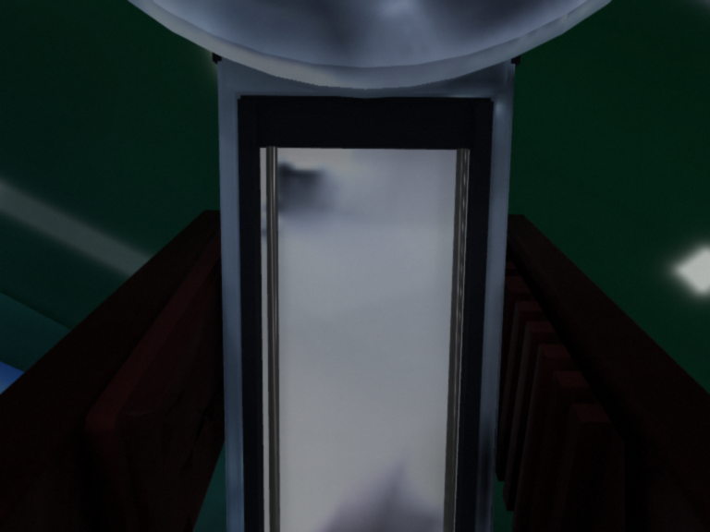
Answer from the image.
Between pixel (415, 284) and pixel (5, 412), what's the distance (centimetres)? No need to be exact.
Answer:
Estimated: 4 centimetres.
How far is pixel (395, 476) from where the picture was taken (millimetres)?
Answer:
It's about 65 millimetres away.
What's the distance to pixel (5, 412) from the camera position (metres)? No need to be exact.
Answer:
It's 0.04 metres away.
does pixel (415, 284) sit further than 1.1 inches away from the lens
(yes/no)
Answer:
Yes
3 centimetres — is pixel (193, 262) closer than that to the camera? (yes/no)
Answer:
No
